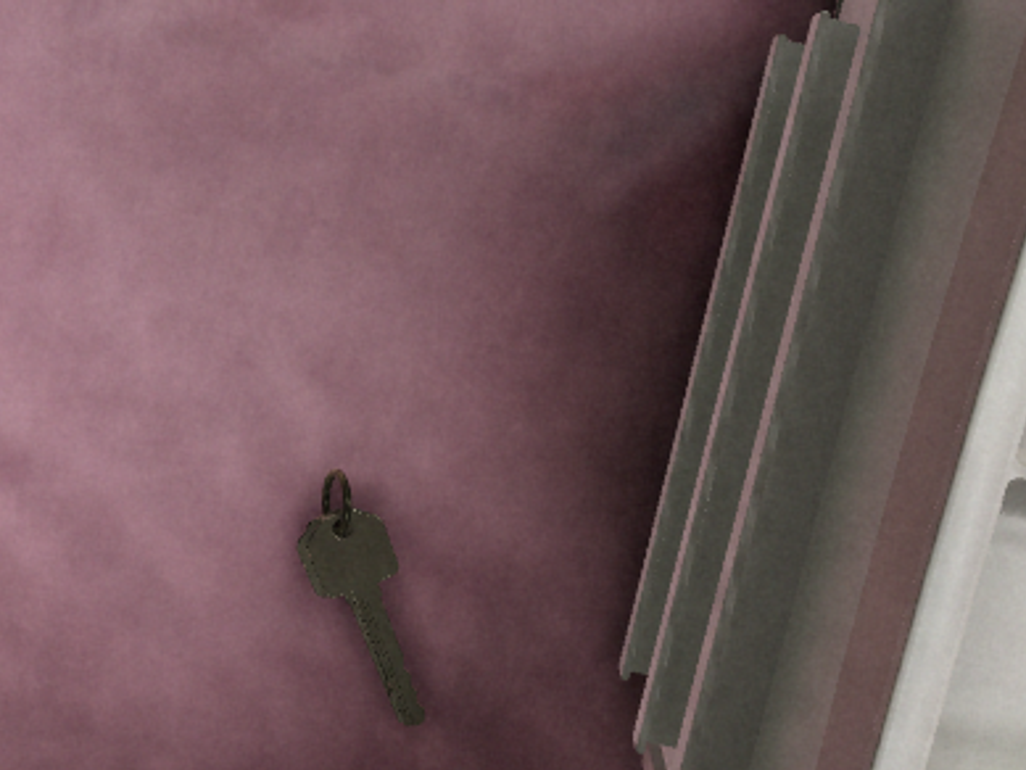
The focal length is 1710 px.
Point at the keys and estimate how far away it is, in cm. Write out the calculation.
Location: (328, 552)
Endpoints: (321, 493), (419, 722)
Size in pixels = sqrt((419 - 321)^2 + (722 - 493)^2) = 249 px
Actual size: about 6.4 cm
Depth = focal length * actual size / size in pixels = 1710 * 6.4 / 249 = 44.0 cm
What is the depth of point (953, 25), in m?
0.288
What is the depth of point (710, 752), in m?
0.321
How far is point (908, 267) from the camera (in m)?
0.283
